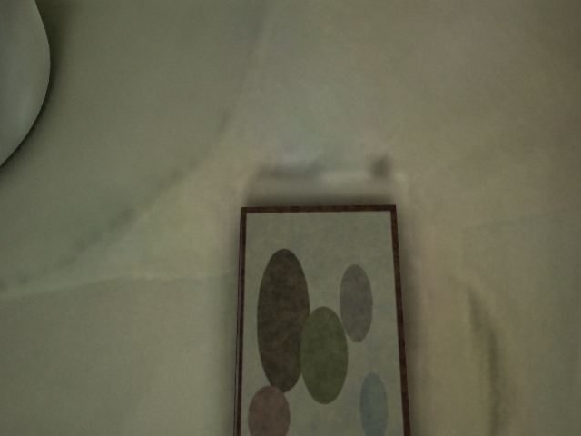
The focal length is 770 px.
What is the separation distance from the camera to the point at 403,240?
0.225 m

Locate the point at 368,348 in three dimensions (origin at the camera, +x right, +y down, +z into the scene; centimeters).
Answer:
(2.0, 3.4, 19.9)

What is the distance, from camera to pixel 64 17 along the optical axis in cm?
26.4

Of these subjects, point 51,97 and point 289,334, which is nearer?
point 289,334

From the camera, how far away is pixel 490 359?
0.209 m

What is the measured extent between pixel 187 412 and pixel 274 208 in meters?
0.060

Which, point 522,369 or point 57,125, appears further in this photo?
point 57,125

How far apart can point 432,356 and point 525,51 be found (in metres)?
0.109

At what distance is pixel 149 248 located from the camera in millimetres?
227

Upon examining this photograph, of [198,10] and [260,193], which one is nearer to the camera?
[260,193]

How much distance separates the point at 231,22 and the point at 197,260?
3.42 inches

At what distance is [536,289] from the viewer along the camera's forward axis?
0.217 meters

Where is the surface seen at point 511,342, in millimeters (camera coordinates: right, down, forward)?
(61, 34, 211)

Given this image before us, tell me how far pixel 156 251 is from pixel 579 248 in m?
0.123

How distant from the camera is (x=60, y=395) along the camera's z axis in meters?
0.209

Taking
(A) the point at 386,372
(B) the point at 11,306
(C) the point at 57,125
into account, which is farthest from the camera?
(C) the point at 57,125

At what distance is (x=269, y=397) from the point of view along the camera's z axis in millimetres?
195

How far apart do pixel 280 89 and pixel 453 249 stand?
76 mm

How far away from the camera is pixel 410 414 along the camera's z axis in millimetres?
204

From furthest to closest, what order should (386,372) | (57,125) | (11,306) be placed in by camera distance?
(57,125) > (11,306) > (386,372)

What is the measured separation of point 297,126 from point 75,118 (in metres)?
0.071

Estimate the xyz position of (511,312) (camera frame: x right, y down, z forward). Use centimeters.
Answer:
(6.2, 2.7, 21.5)

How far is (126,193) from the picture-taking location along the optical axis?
23.5cm
